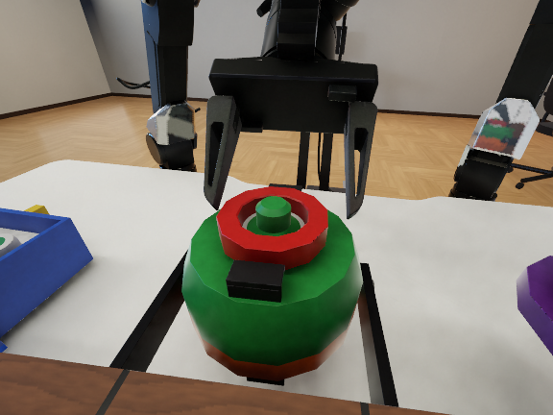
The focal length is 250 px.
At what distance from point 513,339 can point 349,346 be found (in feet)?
0.513

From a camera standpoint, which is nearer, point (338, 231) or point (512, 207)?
point (338, 231)

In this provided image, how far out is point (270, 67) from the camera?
0.156m

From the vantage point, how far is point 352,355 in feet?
0.692

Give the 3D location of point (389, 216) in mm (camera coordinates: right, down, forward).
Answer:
(184, 15, 385)

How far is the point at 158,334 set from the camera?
143 mm

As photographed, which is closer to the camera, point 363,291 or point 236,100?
point 363,291

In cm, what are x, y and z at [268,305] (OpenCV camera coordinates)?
(-0.3, 4.4, 11.1)

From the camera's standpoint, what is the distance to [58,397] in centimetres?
6.5

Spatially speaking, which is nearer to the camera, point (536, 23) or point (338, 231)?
point (338, 231)

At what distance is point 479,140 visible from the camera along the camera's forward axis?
16.21 inches

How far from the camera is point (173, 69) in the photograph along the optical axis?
41.3 cm

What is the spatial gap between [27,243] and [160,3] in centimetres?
31.6

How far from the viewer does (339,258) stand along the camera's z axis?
5.26 inches

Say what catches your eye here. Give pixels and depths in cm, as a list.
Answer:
- ring (306,204): 14.9 cm

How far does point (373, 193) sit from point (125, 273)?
6.049ft

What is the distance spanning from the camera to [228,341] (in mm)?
119

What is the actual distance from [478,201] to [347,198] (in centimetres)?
42.5
